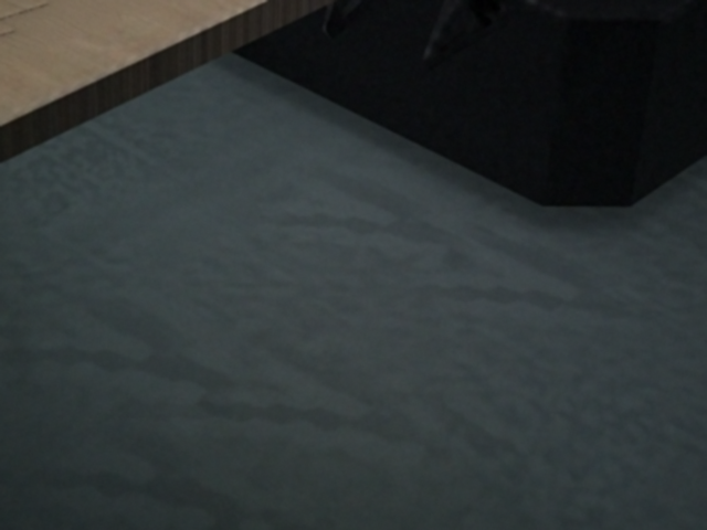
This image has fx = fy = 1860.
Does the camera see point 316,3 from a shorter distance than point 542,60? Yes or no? yes
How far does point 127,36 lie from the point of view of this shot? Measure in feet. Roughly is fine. 3
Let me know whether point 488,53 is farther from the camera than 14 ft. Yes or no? no
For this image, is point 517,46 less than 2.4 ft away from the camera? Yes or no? no
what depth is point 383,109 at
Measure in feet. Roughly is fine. 6
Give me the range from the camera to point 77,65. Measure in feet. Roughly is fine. 3
